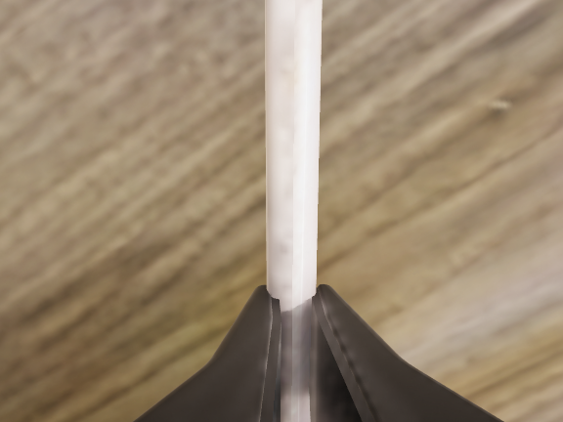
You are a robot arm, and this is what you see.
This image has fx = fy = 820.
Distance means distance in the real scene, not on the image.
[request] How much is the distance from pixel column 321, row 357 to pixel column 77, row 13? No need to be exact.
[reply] The direct distance between pixel column 321, row 357 and pixel column 77, row 13 works out to 8 cm.
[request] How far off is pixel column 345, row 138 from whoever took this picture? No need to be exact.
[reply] The depth at pixel column 345, row 138 is 15 cm.
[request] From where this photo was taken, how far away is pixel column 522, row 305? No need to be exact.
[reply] Pixel column 522, row 305 is at a depth of 17 cm.
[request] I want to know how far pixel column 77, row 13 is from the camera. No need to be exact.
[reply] Along the camera's viewing axis, pixel column 77, row 13 is 14 cm out.
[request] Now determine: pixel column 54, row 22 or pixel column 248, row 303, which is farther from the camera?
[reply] In this photo, of pixel column 54, row 22 and pixel column 248, row 303, the more distant one is pixel column 54, row 22.
